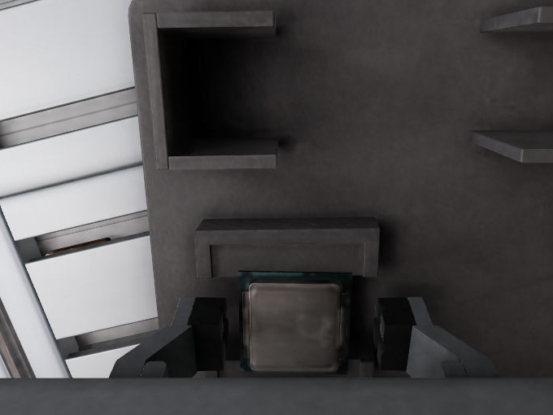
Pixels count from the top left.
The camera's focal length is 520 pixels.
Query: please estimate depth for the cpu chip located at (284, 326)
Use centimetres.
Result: 16.8 centimetres
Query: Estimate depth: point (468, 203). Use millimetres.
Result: 172 millimetres
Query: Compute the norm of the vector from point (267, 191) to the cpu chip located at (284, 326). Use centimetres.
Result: 4.5 centimetres
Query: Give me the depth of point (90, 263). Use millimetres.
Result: 187 millimetres
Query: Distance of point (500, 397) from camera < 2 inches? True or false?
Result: False
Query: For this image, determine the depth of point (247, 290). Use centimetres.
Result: 16.8 centimetres
